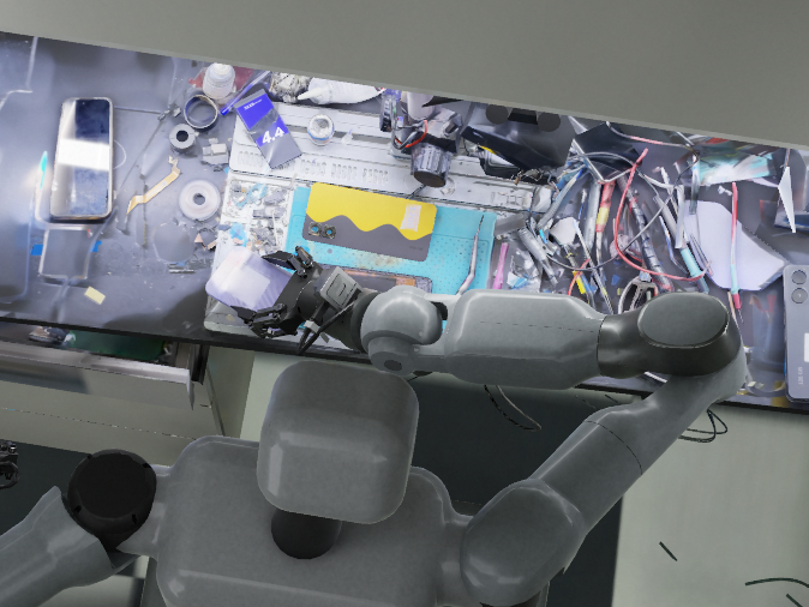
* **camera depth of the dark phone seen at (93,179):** 13.6 ft.
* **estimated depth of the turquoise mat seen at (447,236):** 13.4 ft.
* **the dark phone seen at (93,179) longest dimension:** 0.5 ft.
